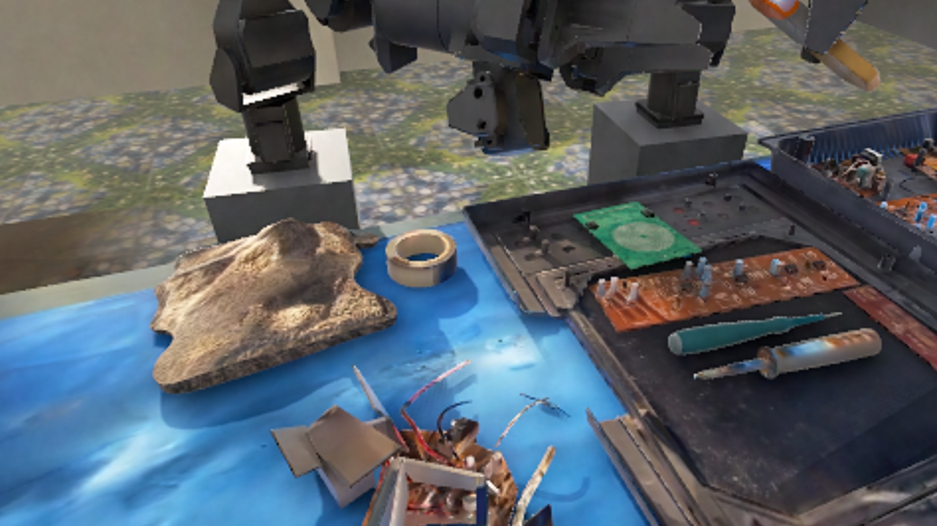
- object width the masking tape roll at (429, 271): 5.4 cm
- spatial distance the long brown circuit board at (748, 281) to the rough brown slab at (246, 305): 36.2 cm
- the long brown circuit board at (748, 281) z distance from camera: 45.1 cm
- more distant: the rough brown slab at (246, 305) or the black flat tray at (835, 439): the rough brown slab
